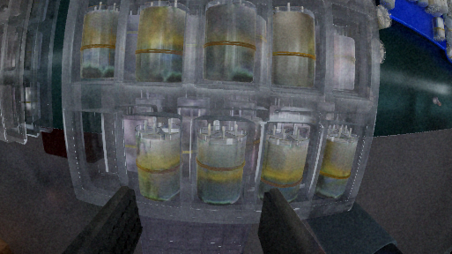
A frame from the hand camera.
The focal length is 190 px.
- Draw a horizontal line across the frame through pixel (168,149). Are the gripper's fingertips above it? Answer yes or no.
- No.
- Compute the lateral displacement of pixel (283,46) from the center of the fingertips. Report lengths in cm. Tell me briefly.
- Measured left/right from the fingertips, pixel (283,46) sits 6 cm right.
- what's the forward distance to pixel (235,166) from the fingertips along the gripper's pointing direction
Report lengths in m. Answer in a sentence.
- The remaining forward travel before the fingers are even with pixel (235,166) is 0.07 m.
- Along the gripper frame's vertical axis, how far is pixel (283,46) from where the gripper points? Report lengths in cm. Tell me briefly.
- Shift 8 cm up.
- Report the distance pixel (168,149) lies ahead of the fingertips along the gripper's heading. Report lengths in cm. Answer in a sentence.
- Measured along the approach axis, the fingertips are short of pixel (168,149) by 7 cm.
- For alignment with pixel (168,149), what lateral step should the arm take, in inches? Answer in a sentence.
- The side offset from the fingertips to pixel (168,149) works out to 1 in left.
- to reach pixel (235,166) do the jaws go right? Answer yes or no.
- Yes
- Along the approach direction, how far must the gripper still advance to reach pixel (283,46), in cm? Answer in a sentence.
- Pixel (283,46) lies ahead of the gripper tips, along the gripper axis, by 6 cm.
